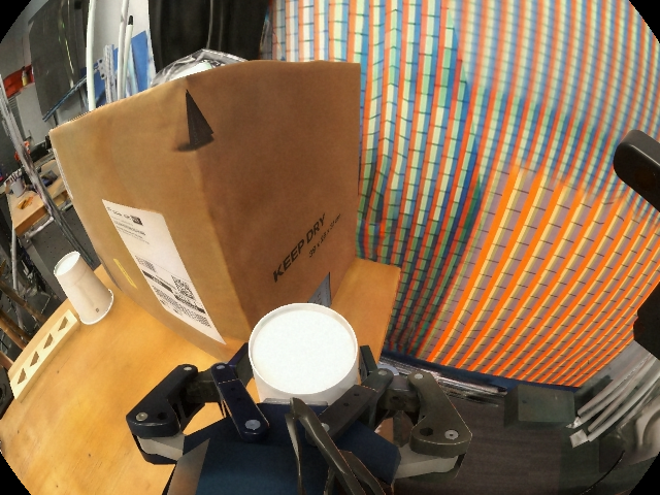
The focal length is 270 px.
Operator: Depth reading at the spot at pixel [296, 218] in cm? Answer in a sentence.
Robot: It's 22.8 cm away.
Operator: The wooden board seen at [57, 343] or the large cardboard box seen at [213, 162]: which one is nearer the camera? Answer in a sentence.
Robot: The closer one is the large cardboard box.
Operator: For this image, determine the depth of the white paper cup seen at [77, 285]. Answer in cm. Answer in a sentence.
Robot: The white paper cup seen at [77, 285] sits about 29.2 cm away.
